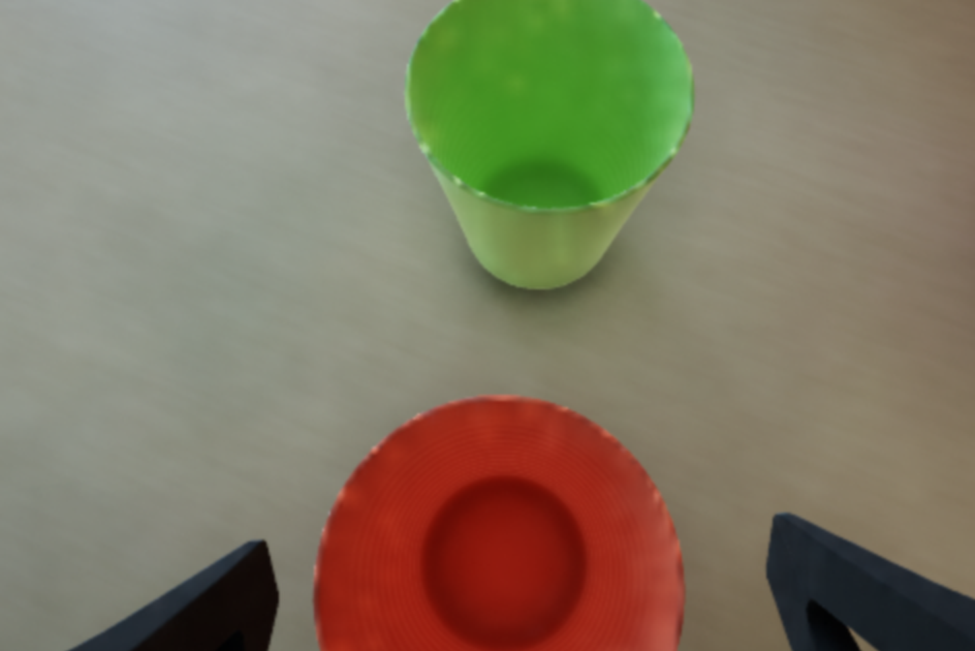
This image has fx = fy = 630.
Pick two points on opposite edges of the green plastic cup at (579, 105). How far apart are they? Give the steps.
Actual size ~ 7.7 cm
Edge pixels: (438, 177), (685, 53)
Size in pixels = sqrt((685 - 438)**2 + (177 - 53)**2) = 276 px
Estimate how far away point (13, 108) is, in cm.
26.8
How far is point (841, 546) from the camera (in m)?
0.09
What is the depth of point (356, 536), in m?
0.15
